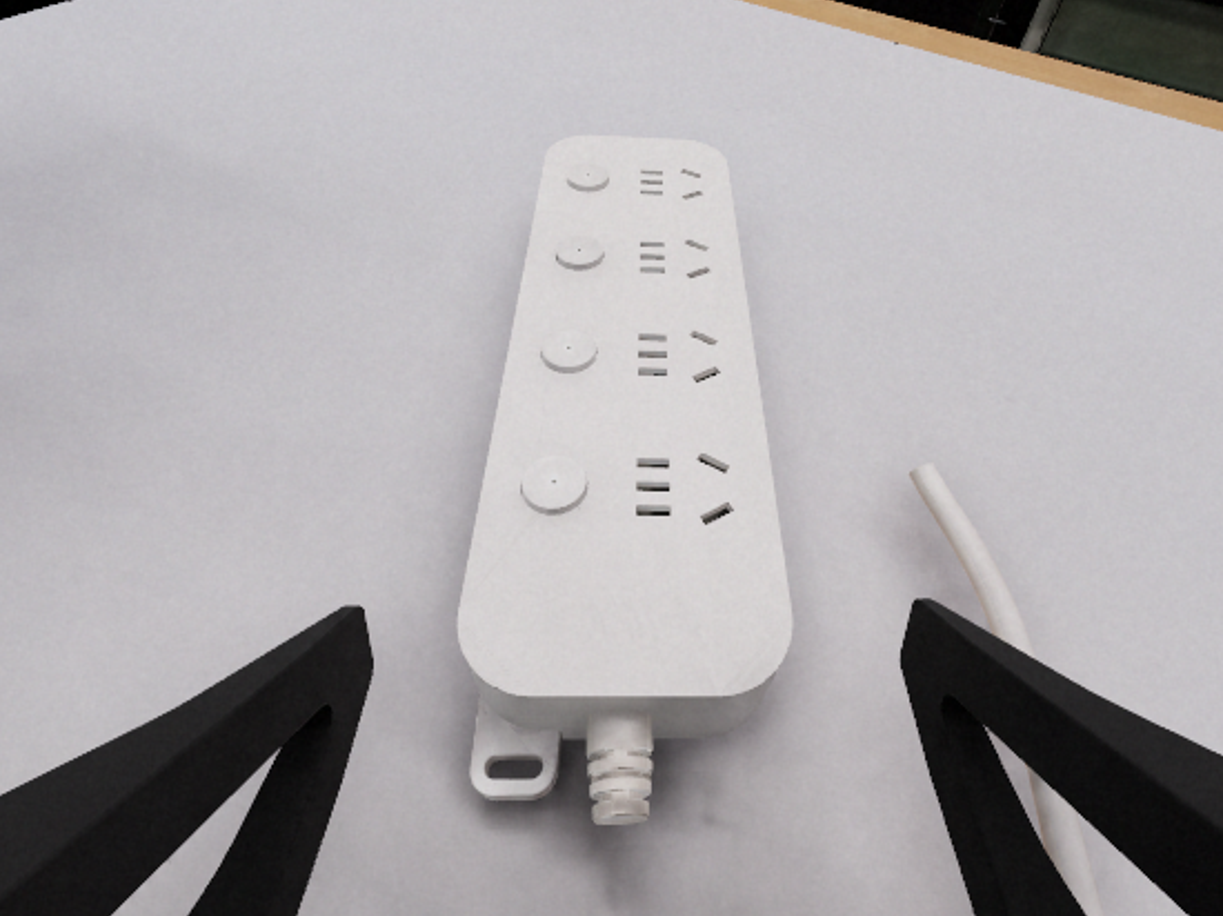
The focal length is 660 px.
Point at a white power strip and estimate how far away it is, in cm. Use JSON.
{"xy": [663, 570], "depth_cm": 13.9}
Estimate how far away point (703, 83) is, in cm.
35.6
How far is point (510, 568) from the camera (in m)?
0.14
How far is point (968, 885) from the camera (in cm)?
9.1
